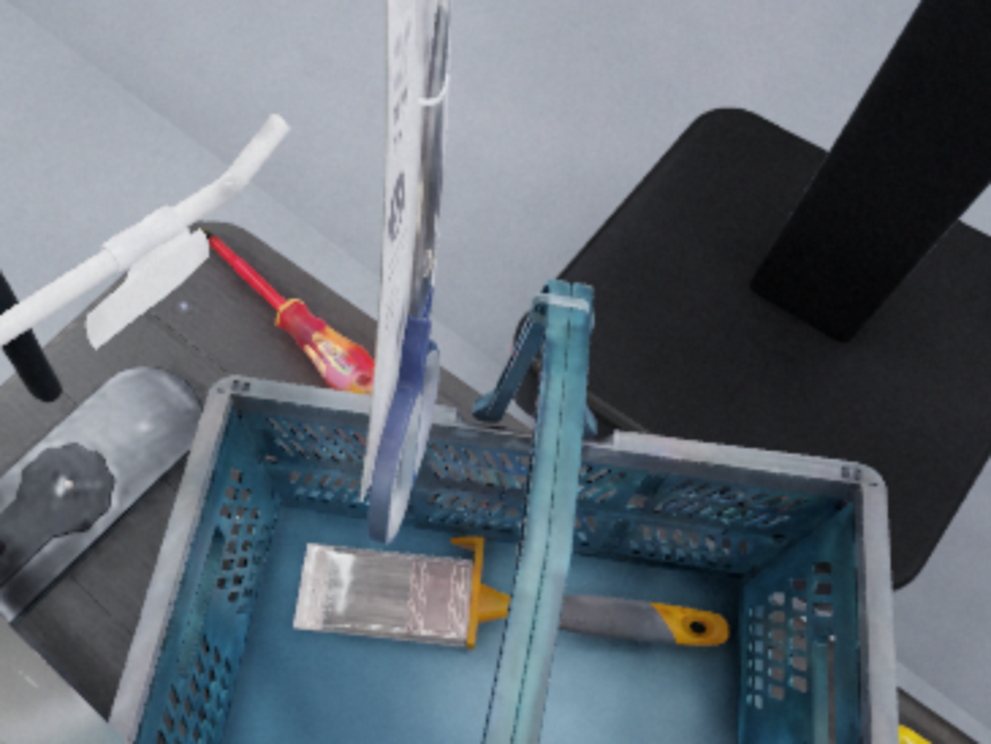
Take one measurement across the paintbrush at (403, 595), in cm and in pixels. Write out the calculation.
Physical size: about 4.9 cm
Endpoints: (398, 640), (408, 554)
Apparent size = sqrt((408 - 398)^2 + (640 - 554)^2) = 87 px
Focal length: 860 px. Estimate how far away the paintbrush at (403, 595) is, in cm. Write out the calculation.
Distance from the camera = focal length * physical size / apparent size = 860 * 4.9 / 87 = 48.4 cm
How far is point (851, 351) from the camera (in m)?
1.129
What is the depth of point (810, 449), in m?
1.077
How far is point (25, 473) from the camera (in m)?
0.544
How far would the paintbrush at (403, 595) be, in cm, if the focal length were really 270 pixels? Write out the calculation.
Distance from the camera = focal length * physical size / apparent size = 270 * 4.9 / 87 = 15.2 cm
